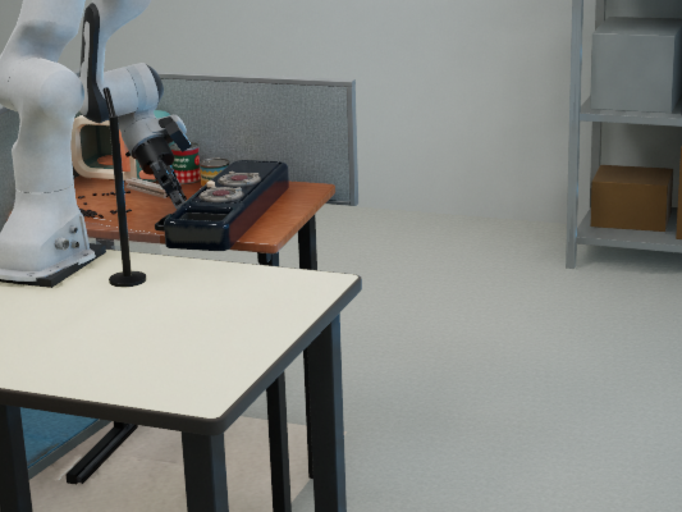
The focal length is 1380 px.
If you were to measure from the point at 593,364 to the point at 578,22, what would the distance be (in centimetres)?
112.7

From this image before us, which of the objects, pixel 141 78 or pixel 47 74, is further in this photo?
pixel 141 78

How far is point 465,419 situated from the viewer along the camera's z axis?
142.09 inches

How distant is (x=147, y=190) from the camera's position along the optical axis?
3120mm

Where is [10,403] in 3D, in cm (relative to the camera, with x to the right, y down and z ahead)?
(-51.5, 23.1, 215.0)

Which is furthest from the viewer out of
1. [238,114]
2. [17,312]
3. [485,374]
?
[485,374]

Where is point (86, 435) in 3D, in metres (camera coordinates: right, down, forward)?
(-0.656, 0.463, 3.555)

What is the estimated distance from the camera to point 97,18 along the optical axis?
2768mm

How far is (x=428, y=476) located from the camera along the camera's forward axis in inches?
130.97

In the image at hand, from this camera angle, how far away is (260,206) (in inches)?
114.84

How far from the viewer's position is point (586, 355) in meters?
3.968

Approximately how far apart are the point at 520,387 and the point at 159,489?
3.476 ft

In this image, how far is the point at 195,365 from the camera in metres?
2.214

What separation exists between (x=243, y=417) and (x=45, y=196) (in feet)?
3.961

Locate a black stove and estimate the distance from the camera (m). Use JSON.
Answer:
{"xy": [184, 227], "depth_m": 2.730}

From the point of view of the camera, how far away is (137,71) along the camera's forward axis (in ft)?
9.510

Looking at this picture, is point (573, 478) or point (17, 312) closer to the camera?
point (17, 312)

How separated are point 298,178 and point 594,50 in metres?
1.623
